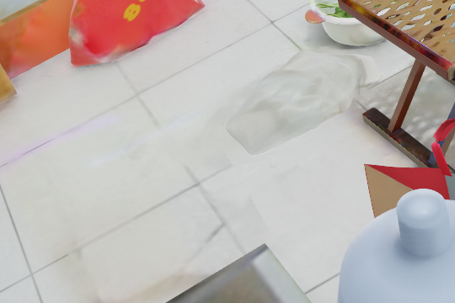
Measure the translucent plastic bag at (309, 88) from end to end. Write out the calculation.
Actual span ≈ 36.7 cm
Edge pixels: (229, 134), (366, 56)
Span in the image = √((366 − 229)² + (134 − 56)²) = 158 px
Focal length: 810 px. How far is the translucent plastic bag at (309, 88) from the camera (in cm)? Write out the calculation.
Depth = focal length × actual span / span in the image = 810 × 36.7 / 158 = 188.1 cm
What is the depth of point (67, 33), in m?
2.296
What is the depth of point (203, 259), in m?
1.619
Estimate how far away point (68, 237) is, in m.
1.774
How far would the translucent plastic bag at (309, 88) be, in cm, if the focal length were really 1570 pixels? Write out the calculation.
Depth = focal length × actual span / span in the image = 1570 × 36.7 / 158 = 364.7 cm
